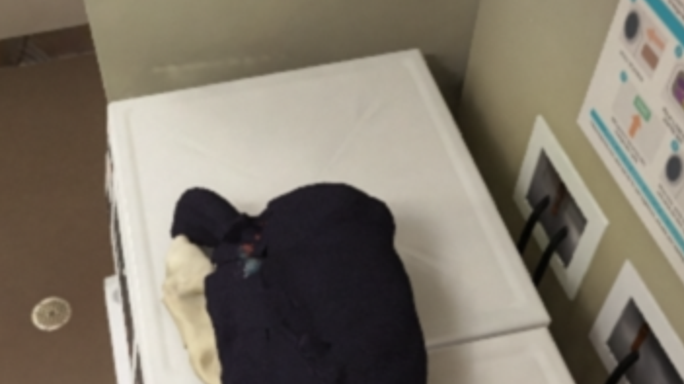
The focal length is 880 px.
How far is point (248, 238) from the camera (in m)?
1.390
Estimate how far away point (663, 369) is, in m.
1.384
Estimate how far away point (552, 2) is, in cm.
148.5
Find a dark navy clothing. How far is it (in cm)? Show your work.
Location: (345, 365)
Edges: (216, 346), (413, 294)
Apparent size = √((413 - 216)² + (346 - 294)²) = 204 px
Actual size ≈ 29.5 cm
Depth = focal length · actual size / apparent size = 880 · 29.5 / 204 = 127.3 cm
